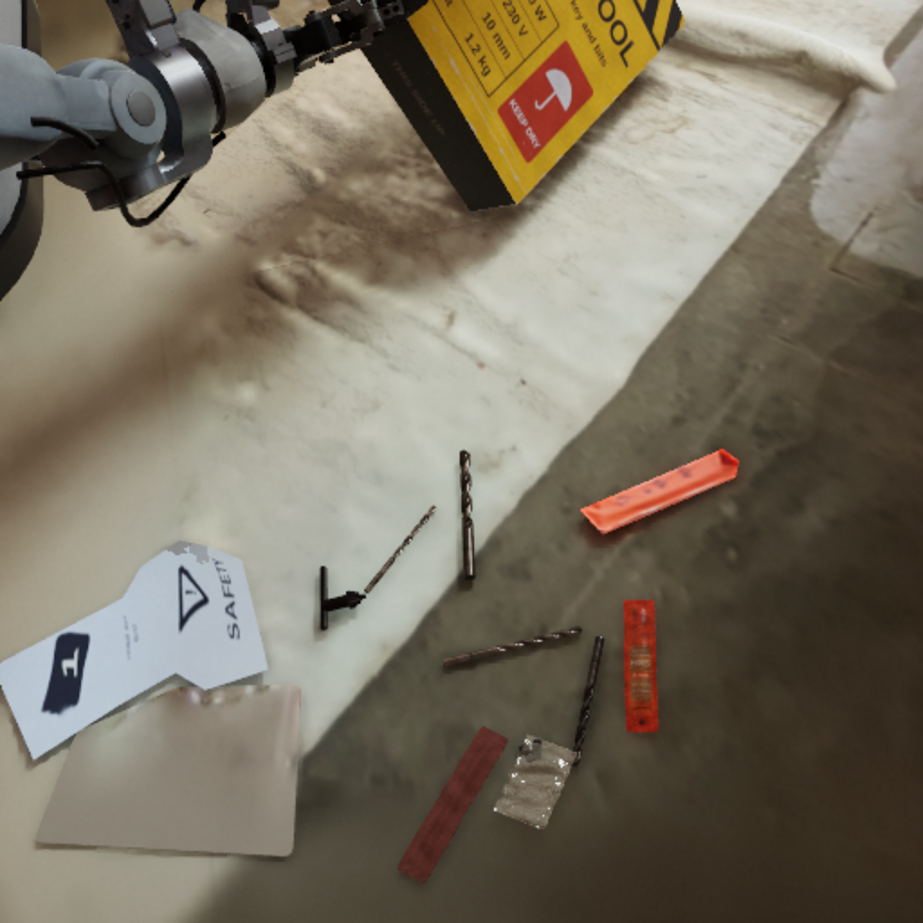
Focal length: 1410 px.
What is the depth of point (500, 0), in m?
1.213
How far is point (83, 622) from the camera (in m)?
1.095
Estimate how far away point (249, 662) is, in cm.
105.6
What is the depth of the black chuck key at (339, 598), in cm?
111.5
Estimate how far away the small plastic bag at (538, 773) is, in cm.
100.7
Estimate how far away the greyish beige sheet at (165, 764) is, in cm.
105.9
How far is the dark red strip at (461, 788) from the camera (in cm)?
99.4
